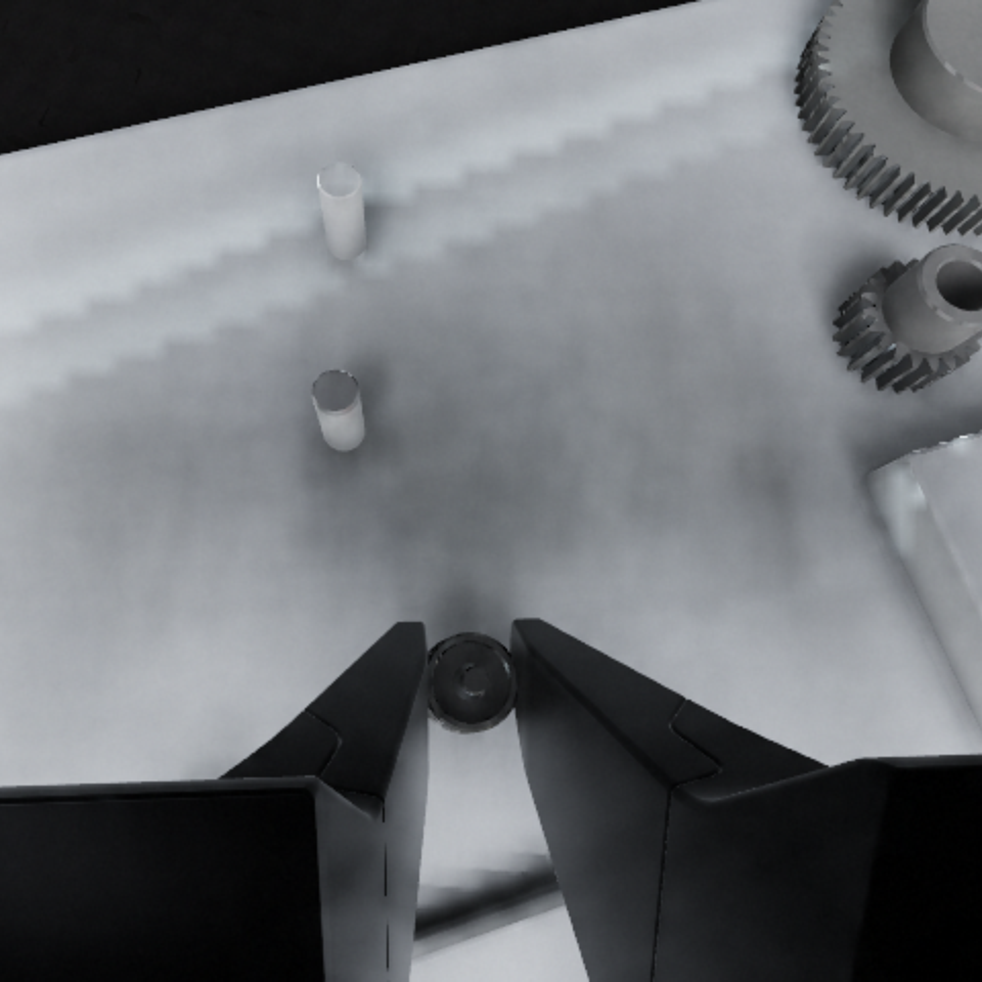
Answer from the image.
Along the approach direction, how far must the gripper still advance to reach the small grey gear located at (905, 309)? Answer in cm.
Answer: approx. 3.2 centimeters
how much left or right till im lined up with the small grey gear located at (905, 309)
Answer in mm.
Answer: 80 millimeters right
